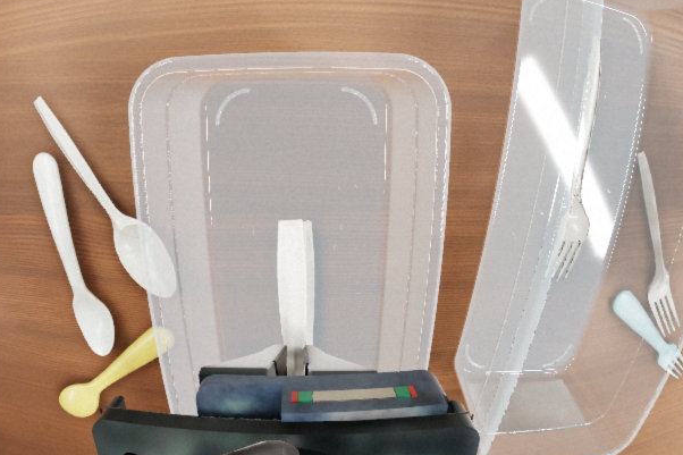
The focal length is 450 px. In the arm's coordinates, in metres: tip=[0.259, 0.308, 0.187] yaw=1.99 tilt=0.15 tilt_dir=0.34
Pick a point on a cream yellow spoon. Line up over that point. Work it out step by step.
Cream yellow spoon: at (75, 396)
Where the gripper would land: (301, 273)
Offset right in the image ~ -0.196 m
Offset up in the image ~ -0.122 m
Image right, in the arm's axes = (cos(yaw), sin(yaw)) = (cos(1.99), sin(1.99)) = (-0.407, 0.913)
Image up, in the arm's axes = (-sin(yaw), cos(yaw)) = (-0.913, -0.407)
Move = offset right * image right + offset up * image up = -0.196 * (-0.407, 0.913) + (-0.122) * (-0.913, -0.407) = (0.191, -0.129) m
Target = tip + move = (0.259, 0.308) + (0.191, -0.129) = (0.450, 0.179) m
Length of the move = sqrt(0.191**2 + (-0.129)**2) = 0.230 m
Lined up before the move (within 0.02 m)? 0.230 >= 0.02, so no
